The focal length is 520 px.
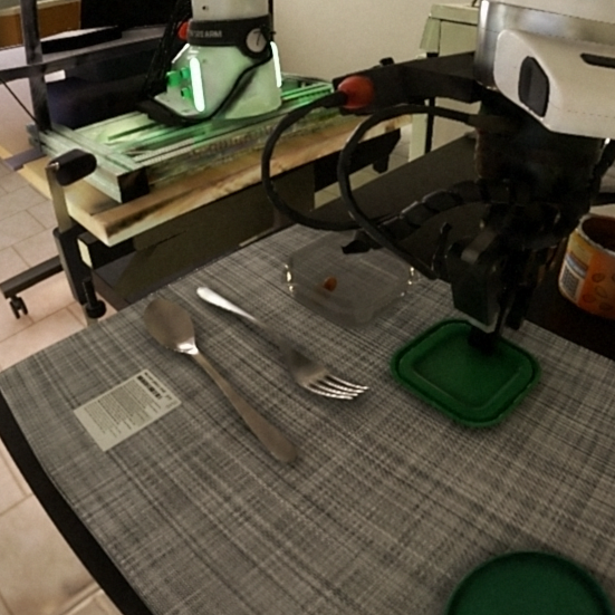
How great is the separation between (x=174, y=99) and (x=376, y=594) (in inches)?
29.48

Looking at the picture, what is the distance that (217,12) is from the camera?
2.029 ft

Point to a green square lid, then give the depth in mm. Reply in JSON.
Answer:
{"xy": [471, 401], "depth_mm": 322}

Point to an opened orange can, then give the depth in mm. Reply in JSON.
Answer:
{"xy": [614, 289], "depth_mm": 367}

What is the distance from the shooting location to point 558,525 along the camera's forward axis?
24.8cm

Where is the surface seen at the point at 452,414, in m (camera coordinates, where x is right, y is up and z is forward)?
(0.089, -0.067, 0.310)

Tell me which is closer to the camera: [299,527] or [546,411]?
[299,527]

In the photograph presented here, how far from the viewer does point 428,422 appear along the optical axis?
31.5cm

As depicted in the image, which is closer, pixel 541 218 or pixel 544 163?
pixel 544 163

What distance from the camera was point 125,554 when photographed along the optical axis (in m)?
0.24

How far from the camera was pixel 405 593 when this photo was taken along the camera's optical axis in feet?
0.74

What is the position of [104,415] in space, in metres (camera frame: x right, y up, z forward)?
(-0.132, -0.072, 0.320)

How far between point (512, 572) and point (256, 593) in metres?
0.13

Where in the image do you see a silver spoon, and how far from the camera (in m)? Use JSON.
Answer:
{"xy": [169, 323], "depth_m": 0.387}

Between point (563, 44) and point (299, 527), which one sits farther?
point (299, 527)

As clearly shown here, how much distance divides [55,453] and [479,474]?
0.837ft

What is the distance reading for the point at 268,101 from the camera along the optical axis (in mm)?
712

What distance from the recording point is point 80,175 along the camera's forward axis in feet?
1.95

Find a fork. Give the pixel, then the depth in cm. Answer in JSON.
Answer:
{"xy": [296, 361], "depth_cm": 35.4}

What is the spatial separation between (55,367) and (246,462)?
0.550 feet

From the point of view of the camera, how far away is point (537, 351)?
0.36 metres
